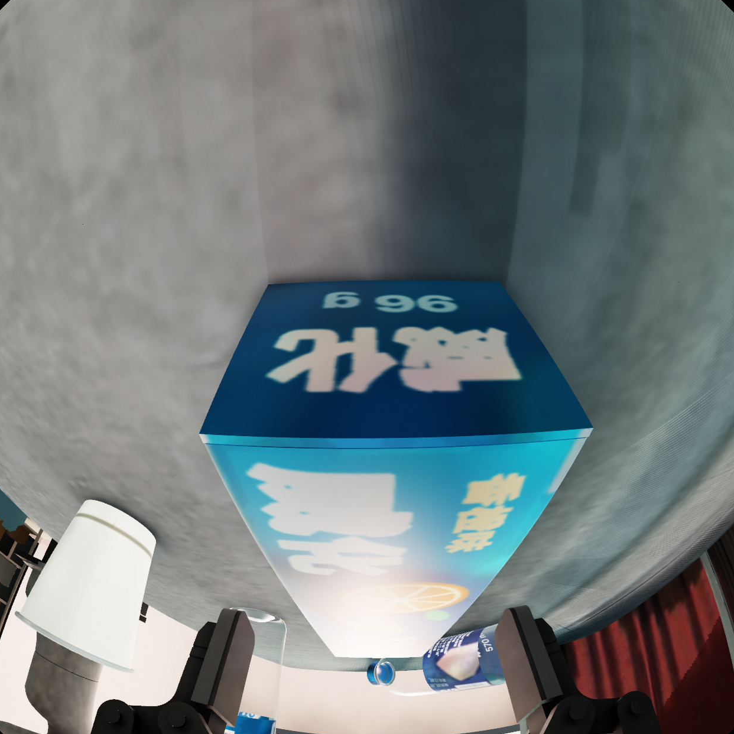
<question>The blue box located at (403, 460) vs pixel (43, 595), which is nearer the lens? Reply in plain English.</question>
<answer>the blue box located at (403, 460)</answer>
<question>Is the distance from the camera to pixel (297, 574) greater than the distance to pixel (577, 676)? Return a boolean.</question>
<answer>false</answer>
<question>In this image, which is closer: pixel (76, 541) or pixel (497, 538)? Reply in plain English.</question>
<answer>Pixel (497, 538) is nearer.</answer>
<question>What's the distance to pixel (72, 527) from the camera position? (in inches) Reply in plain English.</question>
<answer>The camera is 5.2 inches from pixel (72, 527).</answer>
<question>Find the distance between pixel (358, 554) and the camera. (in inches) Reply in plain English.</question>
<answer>The camera is 2.5 inches from pixel (358, 554).</answer>
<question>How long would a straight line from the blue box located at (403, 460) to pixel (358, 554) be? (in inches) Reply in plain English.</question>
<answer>They're about 1.2 inches apart.</answer>
